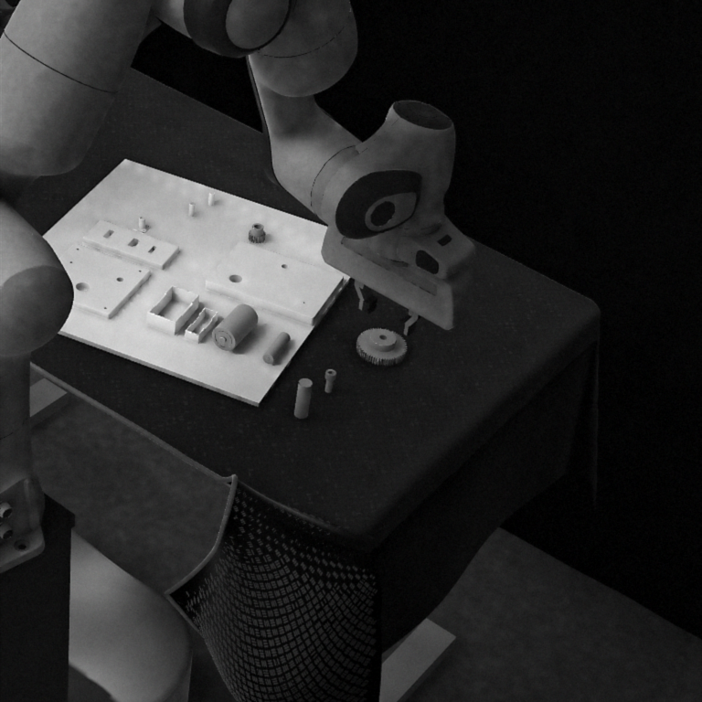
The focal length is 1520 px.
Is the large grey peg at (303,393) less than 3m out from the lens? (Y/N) Y
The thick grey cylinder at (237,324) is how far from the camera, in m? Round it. The depth at the thick grey cylinder at (237,324) is 1.8m.
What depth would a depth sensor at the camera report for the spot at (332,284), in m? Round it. In camera coordinates, the spot at (332,284) has a depth of 2.0m.
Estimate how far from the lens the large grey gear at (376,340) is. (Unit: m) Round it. Relative to the camera, the large grey gear at (376,340) sits at a depth of 1.9m.
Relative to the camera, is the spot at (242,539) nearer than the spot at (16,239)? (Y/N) N
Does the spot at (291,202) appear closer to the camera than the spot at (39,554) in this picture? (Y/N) N
